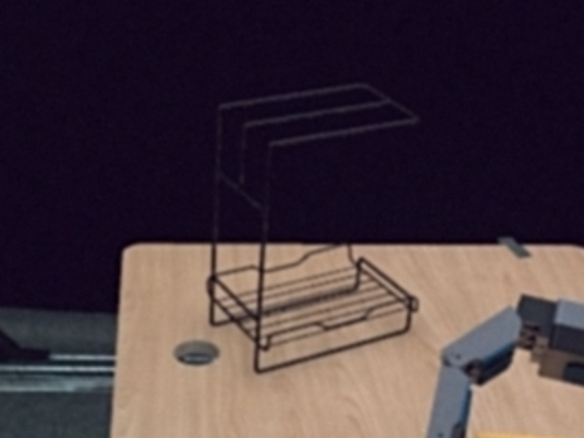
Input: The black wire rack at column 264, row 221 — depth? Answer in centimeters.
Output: 126 cm
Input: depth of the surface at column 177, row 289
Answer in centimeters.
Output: 150 cm
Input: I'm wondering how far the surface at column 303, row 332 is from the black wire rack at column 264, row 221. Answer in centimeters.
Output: 21 cm
